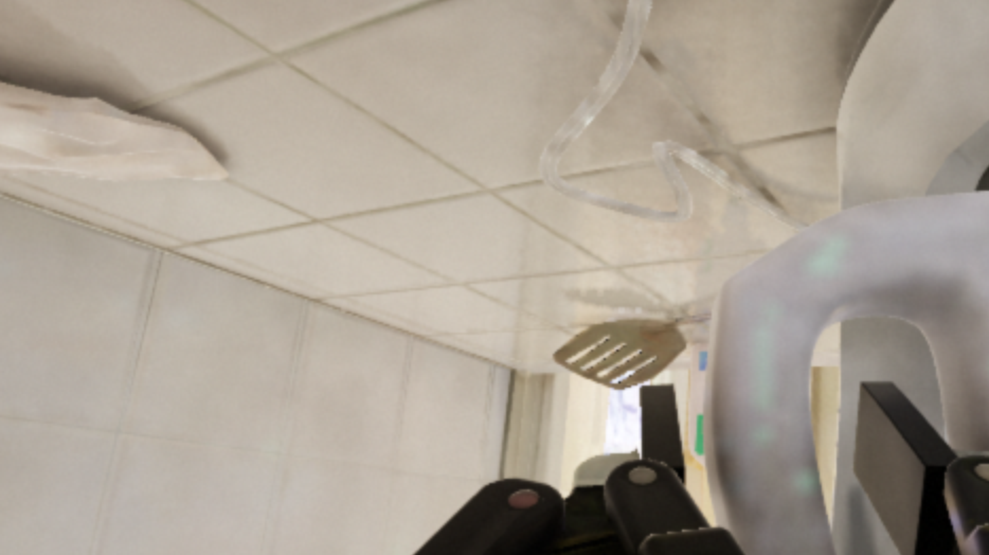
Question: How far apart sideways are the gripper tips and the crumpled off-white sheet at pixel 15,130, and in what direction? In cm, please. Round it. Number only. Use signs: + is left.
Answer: 25

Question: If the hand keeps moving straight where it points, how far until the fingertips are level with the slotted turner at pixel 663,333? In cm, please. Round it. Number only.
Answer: 36

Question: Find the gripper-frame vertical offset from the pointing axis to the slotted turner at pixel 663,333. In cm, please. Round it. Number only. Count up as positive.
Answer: -11

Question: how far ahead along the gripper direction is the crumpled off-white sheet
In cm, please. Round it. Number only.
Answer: 12

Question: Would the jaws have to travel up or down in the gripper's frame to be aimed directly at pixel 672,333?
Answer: down

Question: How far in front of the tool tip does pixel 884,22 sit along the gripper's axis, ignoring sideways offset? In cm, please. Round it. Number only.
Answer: 4

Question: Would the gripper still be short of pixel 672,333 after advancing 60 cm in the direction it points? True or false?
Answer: false

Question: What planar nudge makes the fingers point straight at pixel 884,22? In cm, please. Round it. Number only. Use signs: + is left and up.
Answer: [-3, 8]

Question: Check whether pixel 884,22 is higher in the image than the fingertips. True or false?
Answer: true

